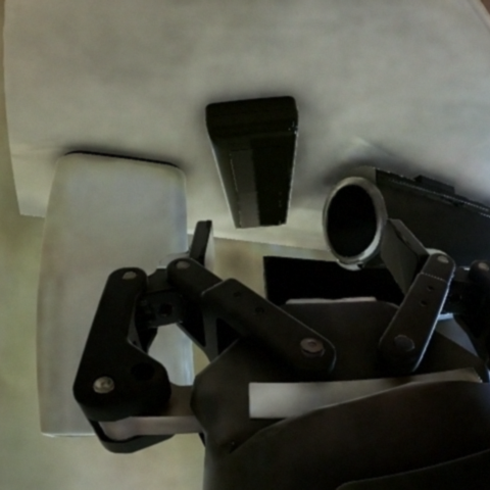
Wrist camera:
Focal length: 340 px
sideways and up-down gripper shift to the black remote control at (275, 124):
Left: 0.011 m / up: 0.047 m
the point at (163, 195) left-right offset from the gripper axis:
Left: 0.082 m
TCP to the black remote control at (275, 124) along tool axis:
0.031 m
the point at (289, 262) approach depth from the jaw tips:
0.154 m
